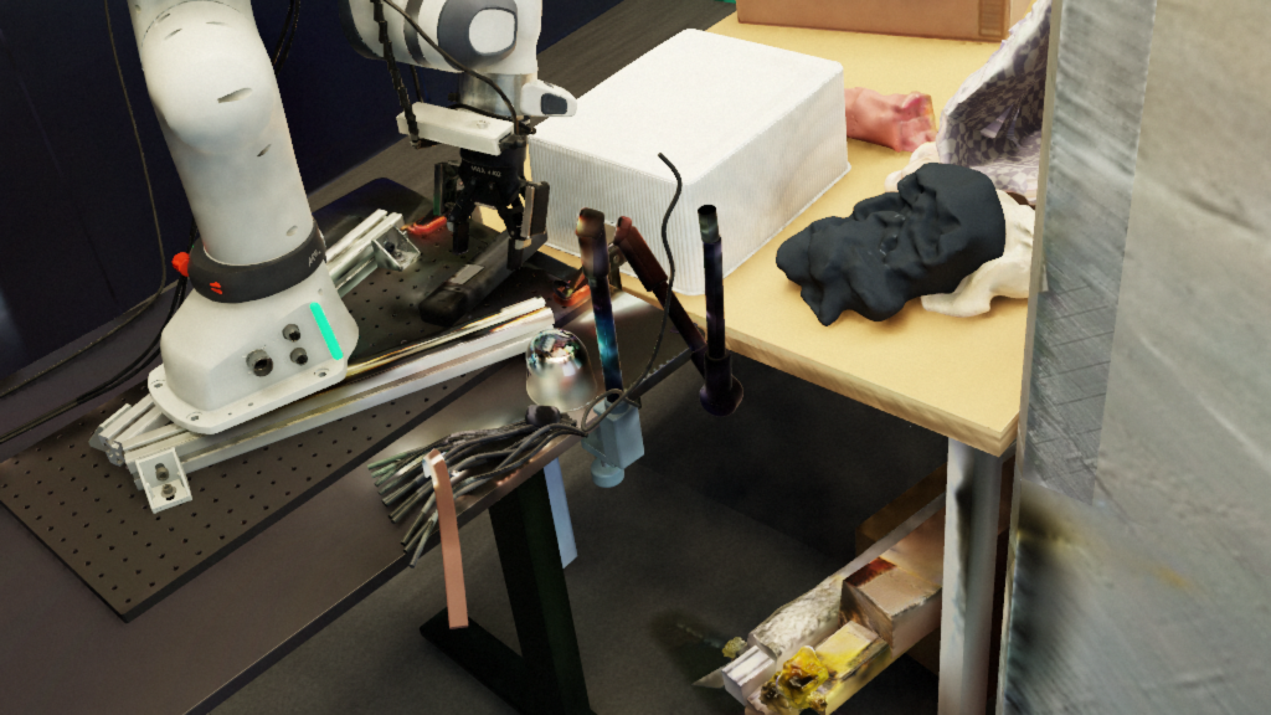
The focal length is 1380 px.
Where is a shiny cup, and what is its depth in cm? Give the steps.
Location: (570, 368)
Edges: (526, 370), (592, 370)
Size in the image = 592 − 526 = 66 px
Real size ≈ 6.9 cm
Depth = focal length × real size ÷ size in the image = 1380 × 6.9 ÷ 66 = 144.3 cm
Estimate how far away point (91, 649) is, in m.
1.233
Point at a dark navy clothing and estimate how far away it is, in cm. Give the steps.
Location: (863, 258)
Edges: (801, 298), (998, 197)
Size in the image = √((998 − 801)² + (298 − 197)²) = 221 px
Real size ≈ 26.3 cm
Depth = focal length × real size ÷ size in the image = 1380 × 26.3 ÷ 221 = 164.2 cm
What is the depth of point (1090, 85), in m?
1.197
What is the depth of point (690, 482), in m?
2.549
